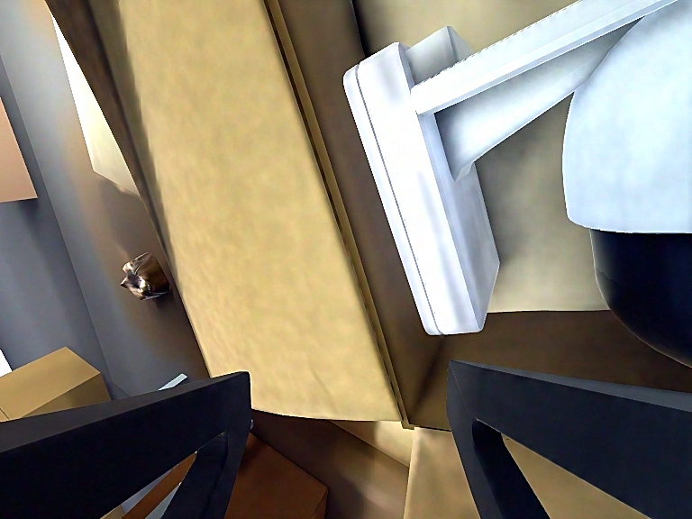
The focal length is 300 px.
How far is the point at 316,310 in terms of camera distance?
19.3 centimetres

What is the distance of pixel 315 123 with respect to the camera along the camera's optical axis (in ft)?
0.518

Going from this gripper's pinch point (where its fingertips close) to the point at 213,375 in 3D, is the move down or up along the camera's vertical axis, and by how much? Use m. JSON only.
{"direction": "down", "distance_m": 0.082}

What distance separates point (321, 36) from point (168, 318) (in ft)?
4.822

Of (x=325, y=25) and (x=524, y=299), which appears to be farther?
(x=524, y=299)

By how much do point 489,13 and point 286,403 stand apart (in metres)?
0.299

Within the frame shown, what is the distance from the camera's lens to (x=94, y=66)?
234 millimetres

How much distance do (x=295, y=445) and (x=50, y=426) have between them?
1378mm

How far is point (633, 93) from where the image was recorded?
10.2cm

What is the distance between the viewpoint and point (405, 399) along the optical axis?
19.4 centimetres

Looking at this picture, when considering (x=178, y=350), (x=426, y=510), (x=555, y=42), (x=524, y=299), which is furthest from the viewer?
(x=178, y=350)

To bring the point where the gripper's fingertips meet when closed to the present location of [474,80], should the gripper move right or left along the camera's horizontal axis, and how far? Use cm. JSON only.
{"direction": "right", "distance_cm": 4.8}

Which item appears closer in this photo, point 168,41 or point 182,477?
point 168,41

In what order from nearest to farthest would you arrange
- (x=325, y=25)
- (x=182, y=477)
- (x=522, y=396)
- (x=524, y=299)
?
1. (x=522, y=396)
2. (x=325, y=25)
3. (x=524, y=299)
4. (x=182, y=477)

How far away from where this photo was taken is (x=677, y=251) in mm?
109

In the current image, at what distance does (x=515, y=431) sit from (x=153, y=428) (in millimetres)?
51

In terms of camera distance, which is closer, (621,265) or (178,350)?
(621,265)

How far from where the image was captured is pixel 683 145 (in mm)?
93

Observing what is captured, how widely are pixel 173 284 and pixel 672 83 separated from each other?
1.402m

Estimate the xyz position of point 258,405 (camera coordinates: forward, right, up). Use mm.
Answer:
(256, -75, -125)

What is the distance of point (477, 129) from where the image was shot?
142 millimetres

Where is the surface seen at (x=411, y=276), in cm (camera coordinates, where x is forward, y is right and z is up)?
(15.5, 3.4, -0.9)

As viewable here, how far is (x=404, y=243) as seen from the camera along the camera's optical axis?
151 mm

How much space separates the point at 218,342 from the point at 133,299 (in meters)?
1.523

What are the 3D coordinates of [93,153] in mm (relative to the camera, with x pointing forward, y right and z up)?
(1176, -996, 417)

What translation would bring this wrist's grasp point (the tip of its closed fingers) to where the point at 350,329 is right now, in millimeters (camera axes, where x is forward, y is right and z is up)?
(112, 2, -11)

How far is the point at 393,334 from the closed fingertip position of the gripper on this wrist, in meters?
0.123
